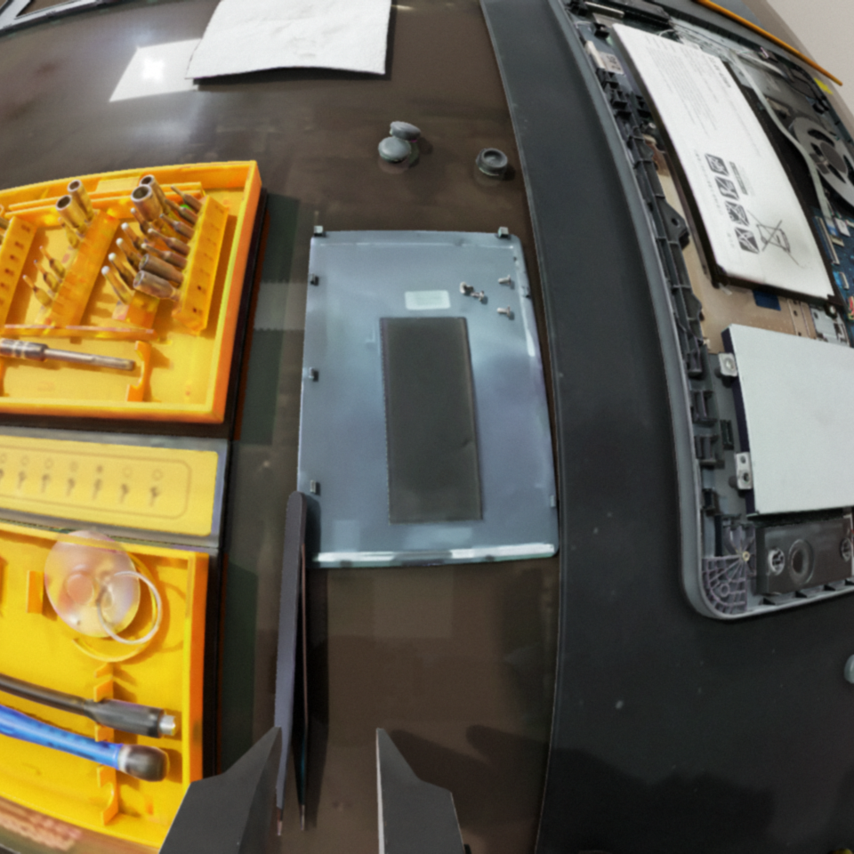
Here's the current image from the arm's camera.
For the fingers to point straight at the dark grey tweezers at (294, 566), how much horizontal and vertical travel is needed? 12 millimetres left, 34 millimetres up
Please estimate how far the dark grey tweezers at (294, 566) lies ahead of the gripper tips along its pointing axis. Around 37 millimetres
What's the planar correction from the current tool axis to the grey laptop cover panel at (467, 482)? 42 millimetres right, 58 millimetres up
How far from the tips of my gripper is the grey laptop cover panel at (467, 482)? Around 87 millimetres
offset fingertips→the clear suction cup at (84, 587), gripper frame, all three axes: 75 millimetres left, 27 millimetres up, 23 millimetres forward
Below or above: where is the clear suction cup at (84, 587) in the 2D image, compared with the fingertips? Above
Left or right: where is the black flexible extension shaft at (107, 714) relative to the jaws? Left
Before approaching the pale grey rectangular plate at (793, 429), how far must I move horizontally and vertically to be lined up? 172 millimetres right, 75 millimetres up
